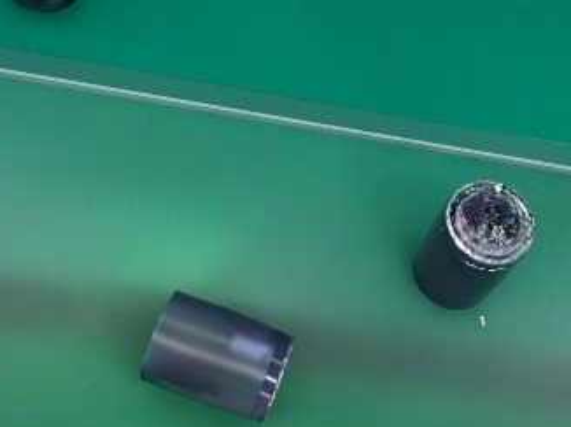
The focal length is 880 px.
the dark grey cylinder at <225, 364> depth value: 58.7 centimetres
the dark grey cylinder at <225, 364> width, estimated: 9.1 centimetres
